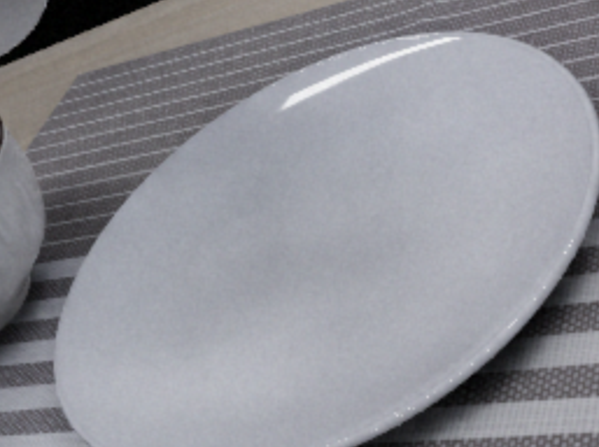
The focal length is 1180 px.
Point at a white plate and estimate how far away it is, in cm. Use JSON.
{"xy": [430, 199], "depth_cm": 39.1}
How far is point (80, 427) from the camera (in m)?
0.376
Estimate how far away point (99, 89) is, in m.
0.612
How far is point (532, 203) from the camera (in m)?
0.362
